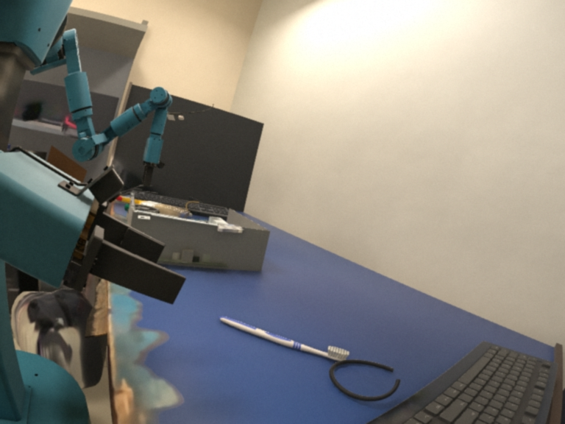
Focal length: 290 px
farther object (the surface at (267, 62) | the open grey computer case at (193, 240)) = surface at (267, 62)
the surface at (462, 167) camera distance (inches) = 27.2
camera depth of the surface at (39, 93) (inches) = 34.7
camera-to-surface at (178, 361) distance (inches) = 10.4
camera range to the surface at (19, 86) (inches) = 16.1
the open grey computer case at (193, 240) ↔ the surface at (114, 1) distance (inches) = 71.3
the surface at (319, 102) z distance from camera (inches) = 47.3
